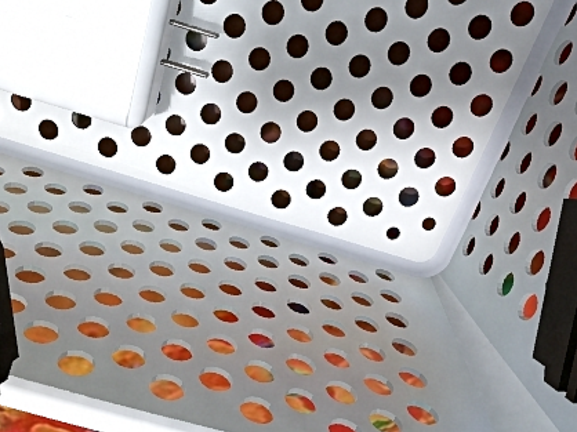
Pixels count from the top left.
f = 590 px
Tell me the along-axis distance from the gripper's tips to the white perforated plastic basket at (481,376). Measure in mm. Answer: 84
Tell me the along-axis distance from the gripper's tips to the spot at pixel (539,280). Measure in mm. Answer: 90
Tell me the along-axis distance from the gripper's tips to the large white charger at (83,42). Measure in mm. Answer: 119
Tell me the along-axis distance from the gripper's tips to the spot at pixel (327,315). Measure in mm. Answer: 97
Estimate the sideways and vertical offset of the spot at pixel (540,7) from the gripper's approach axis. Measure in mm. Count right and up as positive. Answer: [87, 34]
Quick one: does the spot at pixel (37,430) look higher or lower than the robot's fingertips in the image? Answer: lower
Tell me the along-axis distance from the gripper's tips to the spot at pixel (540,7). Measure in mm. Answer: 146
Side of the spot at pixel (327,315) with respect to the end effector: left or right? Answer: right
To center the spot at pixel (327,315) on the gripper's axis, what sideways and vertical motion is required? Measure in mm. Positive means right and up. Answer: [19, -57]
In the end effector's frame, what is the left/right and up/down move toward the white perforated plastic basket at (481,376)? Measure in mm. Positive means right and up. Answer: [66, -70]
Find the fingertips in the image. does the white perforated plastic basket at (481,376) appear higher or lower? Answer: lower
